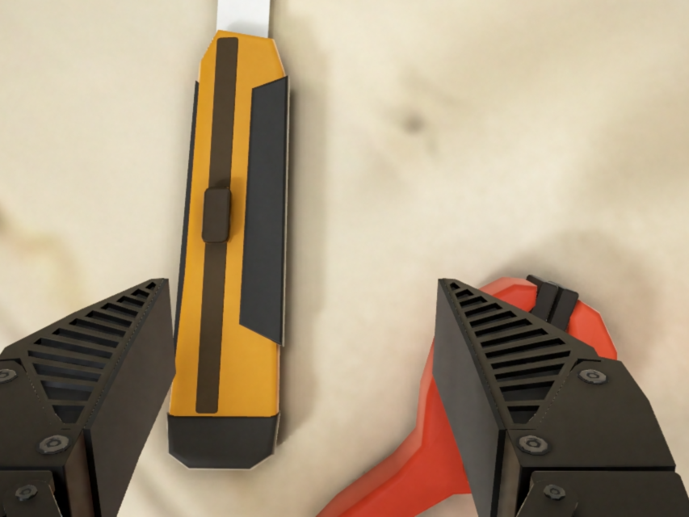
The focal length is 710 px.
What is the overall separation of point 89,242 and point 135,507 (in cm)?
9.1

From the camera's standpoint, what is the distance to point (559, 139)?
0.234 metres

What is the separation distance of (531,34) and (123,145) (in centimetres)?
14.2

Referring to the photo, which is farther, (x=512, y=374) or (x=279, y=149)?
(x=279, y=149)

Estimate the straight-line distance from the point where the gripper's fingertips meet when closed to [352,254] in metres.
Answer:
0.051

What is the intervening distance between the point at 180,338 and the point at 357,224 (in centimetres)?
6.8

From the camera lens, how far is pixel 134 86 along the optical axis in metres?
0.244

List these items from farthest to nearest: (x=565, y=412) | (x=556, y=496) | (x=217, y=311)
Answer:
(x=217, y=311) → (x=565, y=412) → (x=556, y=496)

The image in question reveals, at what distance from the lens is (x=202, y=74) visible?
0.230m

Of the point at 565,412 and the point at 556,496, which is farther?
the point at 565,412

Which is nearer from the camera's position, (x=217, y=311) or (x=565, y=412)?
(x=565, y=412)

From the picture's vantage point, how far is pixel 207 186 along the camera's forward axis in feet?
0.744

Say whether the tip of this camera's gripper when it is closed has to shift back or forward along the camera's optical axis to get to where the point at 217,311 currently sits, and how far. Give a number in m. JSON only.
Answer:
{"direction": "forward", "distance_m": 0.034}

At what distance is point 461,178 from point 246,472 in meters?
0.120

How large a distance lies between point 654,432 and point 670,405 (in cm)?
12.1

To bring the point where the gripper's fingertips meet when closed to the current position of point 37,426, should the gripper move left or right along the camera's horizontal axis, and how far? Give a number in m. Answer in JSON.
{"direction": "left", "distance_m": 0.041}

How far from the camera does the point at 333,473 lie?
0.232 m

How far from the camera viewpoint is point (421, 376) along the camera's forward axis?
232 millimetres

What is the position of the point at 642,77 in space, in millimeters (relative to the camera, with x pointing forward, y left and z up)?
(234, -97, 59)

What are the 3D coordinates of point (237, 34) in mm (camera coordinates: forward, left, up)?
(230, 35, 73)

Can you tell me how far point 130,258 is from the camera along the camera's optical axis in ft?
0.787

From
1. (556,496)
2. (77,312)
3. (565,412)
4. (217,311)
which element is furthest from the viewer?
(217,311)

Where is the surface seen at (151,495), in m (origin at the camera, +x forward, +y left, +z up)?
(0.235, 0.064, -0.079)

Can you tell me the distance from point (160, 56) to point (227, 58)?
3.0 cm

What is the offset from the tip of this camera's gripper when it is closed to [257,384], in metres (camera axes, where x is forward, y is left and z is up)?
(0.033, 0.017, -0.024)

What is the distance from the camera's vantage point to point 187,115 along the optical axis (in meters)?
0.242

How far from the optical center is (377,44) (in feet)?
0.786
